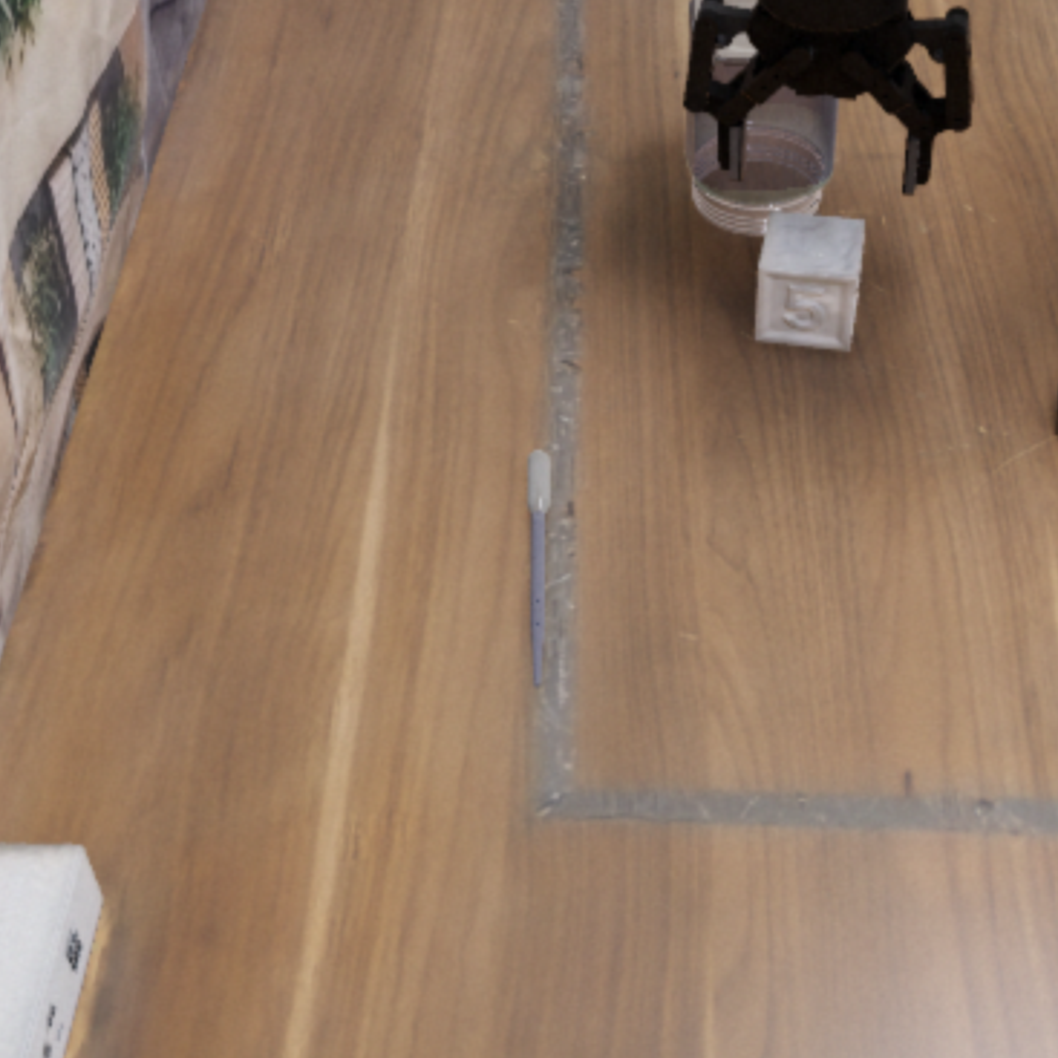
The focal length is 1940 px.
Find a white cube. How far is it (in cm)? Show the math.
Location: (823, 295)
Edges: (801, 345), (815, 216)
Apparent size = sqrt((815 - 801)^2 + (345 - 216)^2) = 130 px
Actual size: about 7.4 cm
Depth = focal length * actual size / apparent size = 1940 * 7.4 / 130 = 110.4 cm
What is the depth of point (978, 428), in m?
1.04
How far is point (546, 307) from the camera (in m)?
1.14
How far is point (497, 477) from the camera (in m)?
1.03
